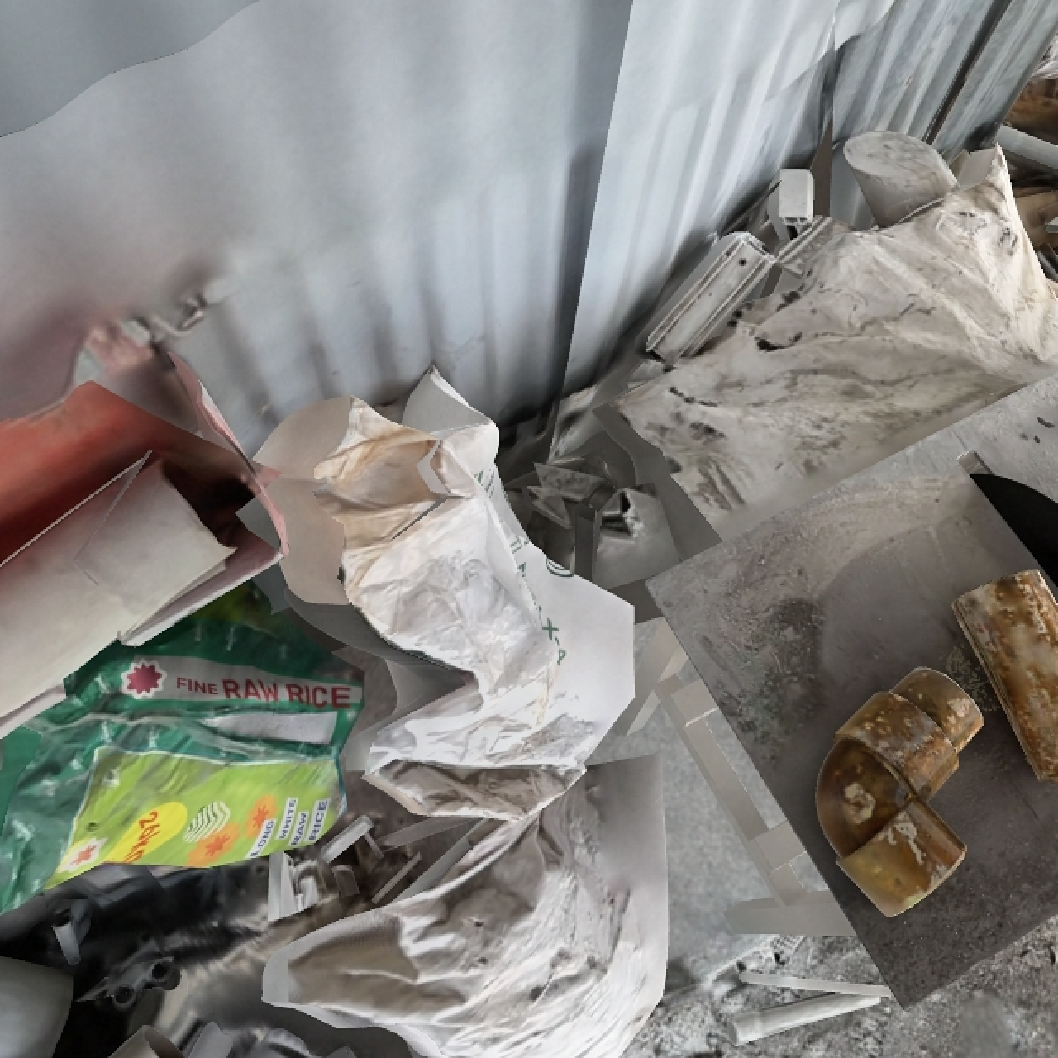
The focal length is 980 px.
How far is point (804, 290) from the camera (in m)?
1.325
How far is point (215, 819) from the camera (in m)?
1.131
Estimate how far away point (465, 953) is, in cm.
106.5
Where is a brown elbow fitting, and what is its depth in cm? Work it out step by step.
Location: (885, 837)
Edge pixels: (836, 860), (981, 715)
Apparent size = √((981 - 836)² + (860 - 715)²) = 205 px
Physical size ≈ 18.4 cm
Distance = focal length · physical size / apparent size = 980 · 18.4 / 205 = 88.0 cm
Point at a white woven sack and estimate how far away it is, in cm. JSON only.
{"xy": [506, 726], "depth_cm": 109.1}
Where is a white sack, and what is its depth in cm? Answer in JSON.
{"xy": [443, 409], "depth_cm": 112.4}
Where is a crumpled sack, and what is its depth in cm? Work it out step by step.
Location: (346, 534)
Edge pixels: (333, 398), (380, 583)
Apparent size = √((380 - 333)² + (583 - 398)²) = 191 px
Physical size ≈ 18.8 cm
Distance = focal length · physical size / apparent size = 980 · 18.8 / 191 = 96.5 cm
